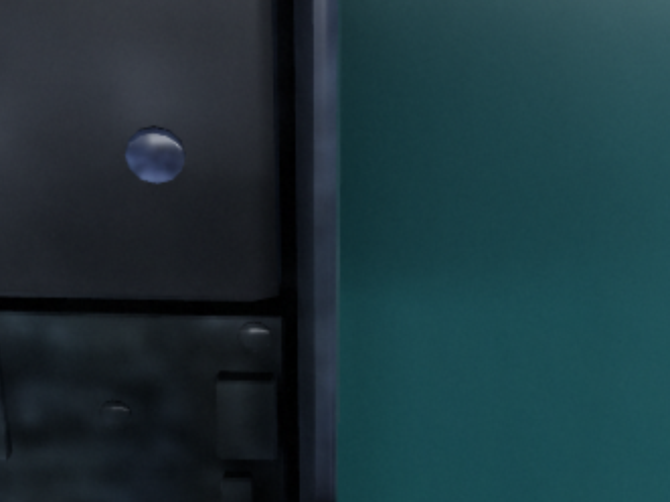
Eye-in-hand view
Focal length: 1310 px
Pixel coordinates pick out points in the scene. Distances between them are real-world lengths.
The direct distance between the point at (618, 17) and the point at (98, 278) works out to 3.5 inches.
A straight line from the point at (142, 345) to the point at (640, 51) would be 3.5 inches long.
The point at (142, 345) is at a depth of 5.9 inches.
The point at (640, 51) is more remote from the camera than the point at (106, 134) by 2.1 inches.
From the viewpoint of this photo, the point at (98, 278) is 5.7 inches away.
In this image, the depth of the point at (371, 274) is roughly 8.2 inches.
Judging by eye, the point at (209, 332) is 5.8 inches from the camera.
In this image, the depth of the point at (618, 17) is roughly 7.4 inches.
